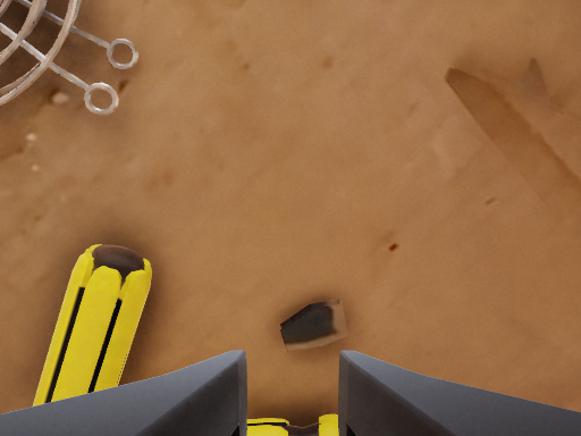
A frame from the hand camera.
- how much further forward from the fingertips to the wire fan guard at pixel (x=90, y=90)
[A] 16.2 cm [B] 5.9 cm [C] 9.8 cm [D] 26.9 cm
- [B]
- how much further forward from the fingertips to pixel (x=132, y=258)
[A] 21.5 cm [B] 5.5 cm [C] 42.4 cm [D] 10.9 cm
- [B]
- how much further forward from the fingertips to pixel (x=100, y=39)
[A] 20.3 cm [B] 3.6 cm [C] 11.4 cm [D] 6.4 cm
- [D]
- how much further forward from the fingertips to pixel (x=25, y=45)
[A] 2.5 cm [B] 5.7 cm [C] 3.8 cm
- [B]
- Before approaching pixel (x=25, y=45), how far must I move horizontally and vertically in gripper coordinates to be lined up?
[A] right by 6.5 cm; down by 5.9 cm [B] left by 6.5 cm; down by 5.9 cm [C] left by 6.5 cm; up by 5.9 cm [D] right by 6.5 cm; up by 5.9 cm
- [C]
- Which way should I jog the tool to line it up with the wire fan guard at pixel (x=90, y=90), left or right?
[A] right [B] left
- [B]
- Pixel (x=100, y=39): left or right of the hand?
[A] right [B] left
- [B]
